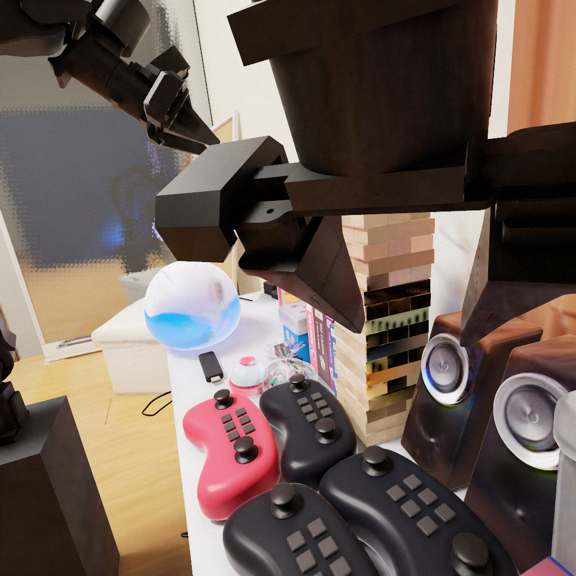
The wooden stacking block at (354,247) has a depth from the camera of 0.337 metres.
From where the picture was taken, the red game controller at (233,423) is about 0.375 metres away.
The distance between the lens and the spot at pixel (351,246) is 0.342 metres.
The spot at pixel (67,237) appears at a camera distance of 1.445 metres.
The range from the camera to the spot at pixel (431,346) is 0.343 metres.
